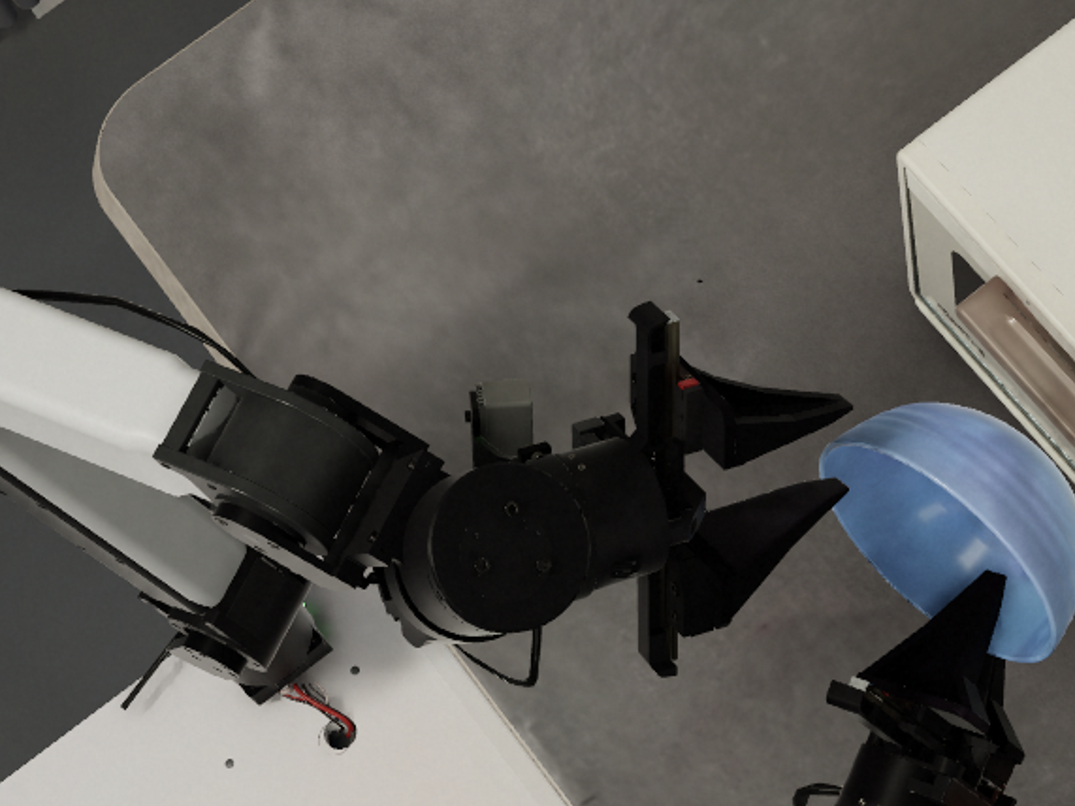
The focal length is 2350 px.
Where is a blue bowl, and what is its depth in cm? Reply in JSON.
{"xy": [955, 477], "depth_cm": 98.1}
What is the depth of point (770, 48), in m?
1.44
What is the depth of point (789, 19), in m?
1.44
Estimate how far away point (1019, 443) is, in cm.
100.3
